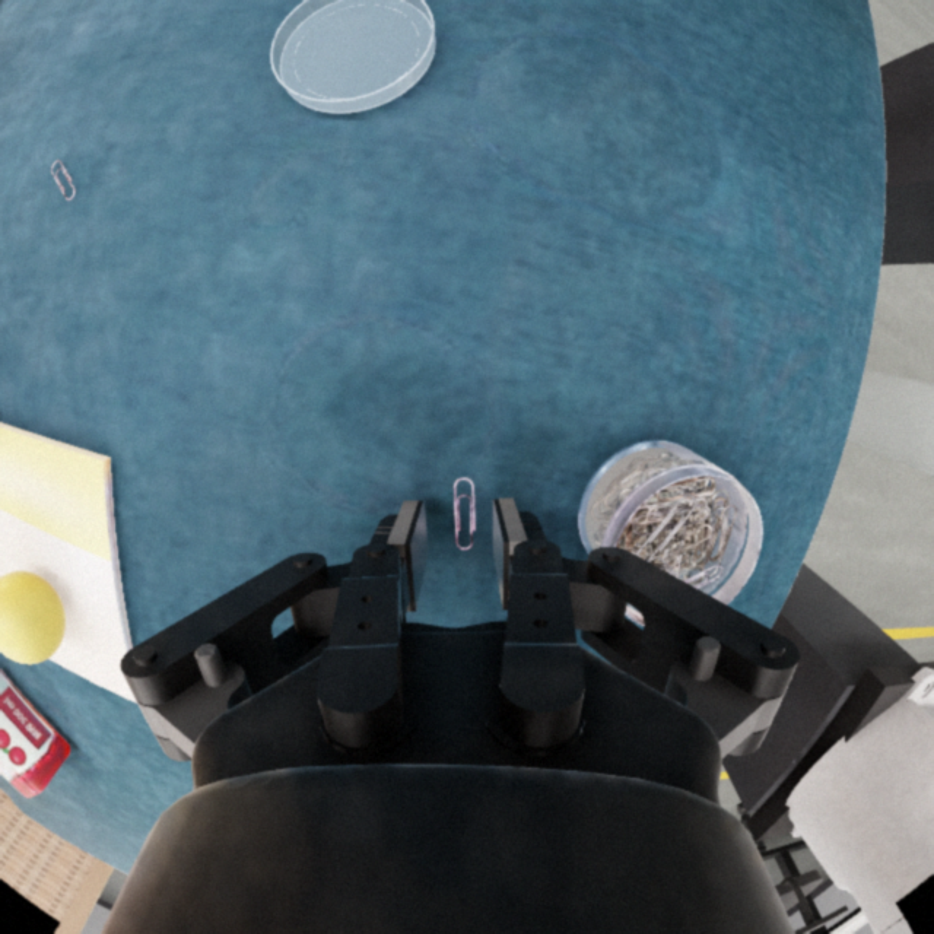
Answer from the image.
From the viewpoint of this photo, the clear round lid at pixel (356, 70) is 5 in away.
Relative to the gripper, the clear round lid at pixel (356, 70) is on the left.
In camera coordinates, the spot at (850, 158) has a depth of 5 in.
To center the spot at (507, 155) on the tool axis, the gripper moves 1 in to the right and 5 in up.
Along its own axes, the gripper should go toward the spot at (743, 283) by 4 in to the right and 4 in up.
Measured left/right from the fingertips, the spot at (850, 158) sits 7 in to the right.
